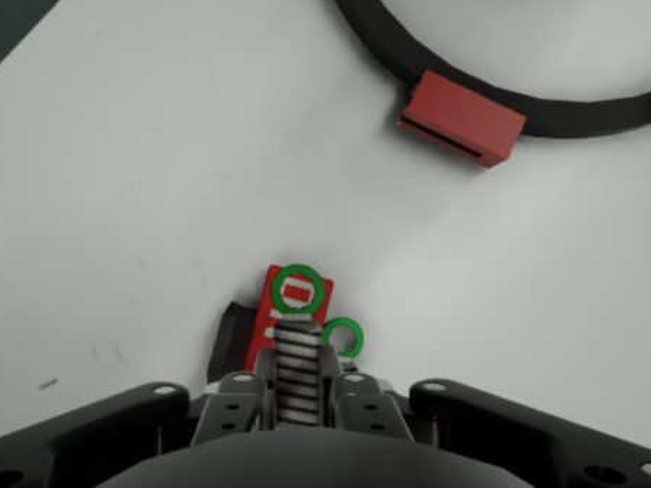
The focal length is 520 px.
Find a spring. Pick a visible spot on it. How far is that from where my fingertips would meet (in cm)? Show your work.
Where the fingertips would meet: at (296, 375), depth ≈ 17.4 cm
Spring: at (298, 405), depth ≈ 16.3 cm
Forward = object depth - fingertip depth = 16.3 - 17.4 = -1.1 cm
Right of the fingertips ≈ 0.0 cm
Down from the fingertips ≈ 0.6 cm
Straight-line distance = √(forward² + right² + down²) = √((-1.1)² + 0.0² + 0.6²) = 1.3 cm
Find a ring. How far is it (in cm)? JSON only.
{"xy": [445, 120], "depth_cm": 21.4}
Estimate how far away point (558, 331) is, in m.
0.225
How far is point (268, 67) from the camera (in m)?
0.238
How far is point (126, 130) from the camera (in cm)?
23.4
